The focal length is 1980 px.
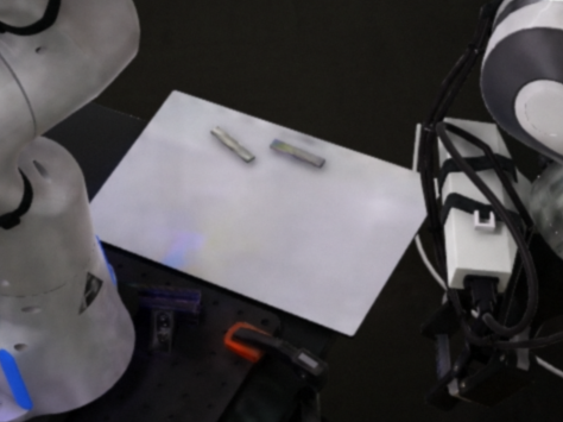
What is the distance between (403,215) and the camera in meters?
1.87

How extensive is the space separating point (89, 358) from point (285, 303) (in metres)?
0.22

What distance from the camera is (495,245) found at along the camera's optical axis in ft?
4.11

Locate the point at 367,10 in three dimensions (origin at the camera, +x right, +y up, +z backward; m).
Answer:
(0.137, 0.319, -3.152)

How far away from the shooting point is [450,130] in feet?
4.25

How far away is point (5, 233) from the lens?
4.990ft

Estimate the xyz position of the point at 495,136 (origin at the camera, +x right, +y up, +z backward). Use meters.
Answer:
(0.143, 0.050, -1.320)

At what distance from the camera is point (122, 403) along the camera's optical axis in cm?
174.1

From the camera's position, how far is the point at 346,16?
314.5cm

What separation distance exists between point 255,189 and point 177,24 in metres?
1.29

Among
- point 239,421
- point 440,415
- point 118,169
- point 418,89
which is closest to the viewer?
point 239,421

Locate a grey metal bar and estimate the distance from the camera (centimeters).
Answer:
(238, 146), 193.4 centimeters

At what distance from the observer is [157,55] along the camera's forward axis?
10.199 ft

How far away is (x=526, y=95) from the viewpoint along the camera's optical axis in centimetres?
120.0

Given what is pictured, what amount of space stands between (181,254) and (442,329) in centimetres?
46.4

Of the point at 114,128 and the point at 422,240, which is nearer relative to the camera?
the point at 114,128

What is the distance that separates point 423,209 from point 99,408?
36.7cm
